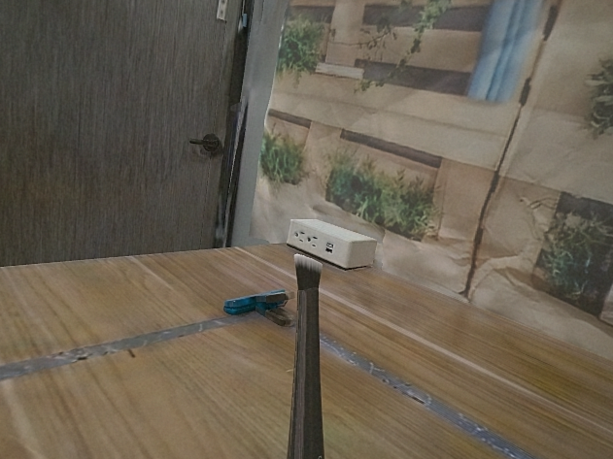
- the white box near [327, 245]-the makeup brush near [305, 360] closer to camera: The makeup brush.
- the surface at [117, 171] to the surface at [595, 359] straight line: 1.762 meters.
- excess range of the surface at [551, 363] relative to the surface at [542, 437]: 0.127 meters.
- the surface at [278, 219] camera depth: 0.904 meters.
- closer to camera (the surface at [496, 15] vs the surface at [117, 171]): The surface at [496, 15].
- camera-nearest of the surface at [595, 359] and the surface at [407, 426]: The surface at [407, 426].
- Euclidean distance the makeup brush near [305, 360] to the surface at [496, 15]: 0.549 meters.
